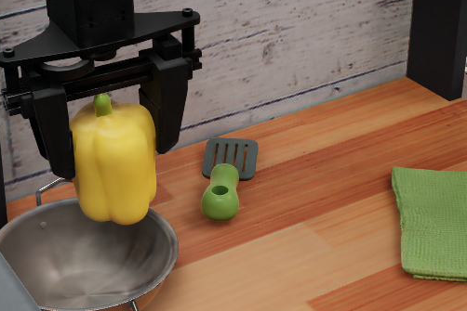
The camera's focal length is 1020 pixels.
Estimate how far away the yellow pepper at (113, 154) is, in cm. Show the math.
Actual size ≈ 6.2 cm
Opposite edges: (111, 100), (117, 222)
Apparent size = √((117 − 111)² + (222 − 100)²) = 122 px
Depth = focal length × actual size ÷ apparent size = 1020 × 6.2 ÷ 122 = 51.8 cm
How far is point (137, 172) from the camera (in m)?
0.498
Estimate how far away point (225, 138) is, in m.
0.666
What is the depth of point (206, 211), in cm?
59.2
